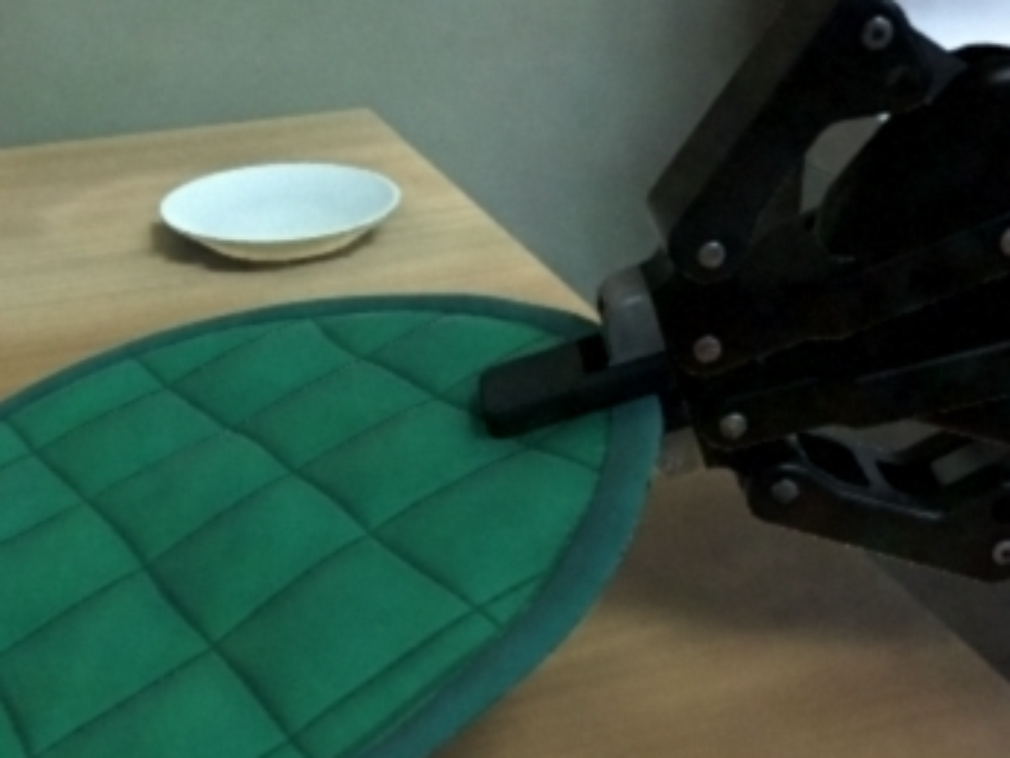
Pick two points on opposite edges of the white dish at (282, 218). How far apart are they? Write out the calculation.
True size ≈ 8.9 cm
Opposite edges: (161, 212), (391, 212)
Size in the image = 391 - 161 = 230 px
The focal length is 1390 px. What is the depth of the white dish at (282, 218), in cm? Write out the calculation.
Depth = focal length * true size / size in the image = 1390 * 8.9 / 230 = 53.8 cm
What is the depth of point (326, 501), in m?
0.268
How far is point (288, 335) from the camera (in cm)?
34.6
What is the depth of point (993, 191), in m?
0.251
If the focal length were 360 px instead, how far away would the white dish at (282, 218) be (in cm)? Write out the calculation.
Depth = focal length * true size / size in the image = 360 * 8.9 / 230 = 13.9 cm
